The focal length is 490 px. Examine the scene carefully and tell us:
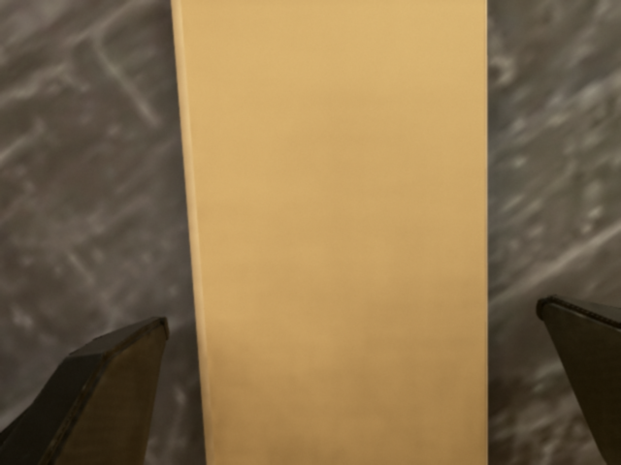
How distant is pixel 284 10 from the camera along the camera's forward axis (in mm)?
94

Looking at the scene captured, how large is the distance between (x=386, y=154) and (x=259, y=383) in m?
0.054

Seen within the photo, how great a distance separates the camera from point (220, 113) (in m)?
0.096

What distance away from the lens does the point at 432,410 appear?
0.104 metres

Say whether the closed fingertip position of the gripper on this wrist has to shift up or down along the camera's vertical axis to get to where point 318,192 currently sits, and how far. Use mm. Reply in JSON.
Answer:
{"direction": "up", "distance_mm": 26}

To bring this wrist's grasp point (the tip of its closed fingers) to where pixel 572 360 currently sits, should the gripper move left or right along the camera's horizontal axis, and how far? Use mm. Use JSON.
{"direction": "right", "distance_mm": 41}

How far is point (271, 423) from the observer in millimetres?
104

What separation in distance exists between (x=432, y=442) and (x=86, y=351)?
0.072 meters

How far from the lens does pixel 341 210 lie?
0.099 m

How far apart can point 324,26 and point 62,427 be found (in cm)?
8.0

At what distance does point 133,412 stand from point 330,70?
0.237 feet

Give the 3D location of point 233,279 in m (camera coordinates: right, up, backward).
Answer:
(-0.016, -0.010, -0.100)

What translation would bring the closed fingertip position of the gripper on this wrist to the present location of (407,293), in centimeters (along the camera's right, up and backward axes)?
(1.1, 0.6, 0.7)

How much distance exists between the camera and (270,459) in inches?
4.12

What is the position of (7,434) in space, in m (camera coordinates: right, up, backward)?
(-0.044, -0.029, -0.072)

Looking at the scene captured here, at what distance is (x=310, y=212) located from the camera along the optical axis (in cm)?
9.9

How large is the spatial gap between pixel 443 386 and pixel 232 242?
54mm

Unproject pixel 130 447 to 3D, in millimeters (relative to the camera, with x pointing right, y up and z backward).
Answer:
(-30, -36, -83)

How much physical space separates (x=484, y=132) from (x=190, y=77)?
5.9 centimetres

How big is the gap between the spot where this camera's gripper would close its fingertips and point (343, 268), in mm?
13

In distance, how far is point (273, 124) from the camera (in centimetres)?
9.7

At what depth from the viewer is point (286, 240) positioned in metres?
0.099
